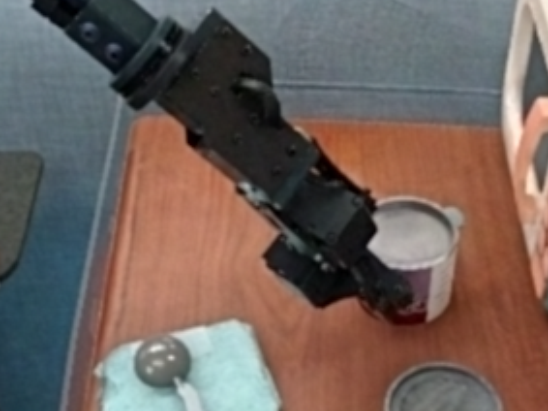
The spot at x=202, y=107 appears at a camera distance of 48.2 cm.
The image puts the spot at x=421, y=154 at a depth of 80.2 cm.
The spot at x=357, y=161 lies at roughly 79.7 cm from the camera.
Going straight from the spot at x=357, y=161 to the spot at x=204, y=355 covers 22.1 cm.
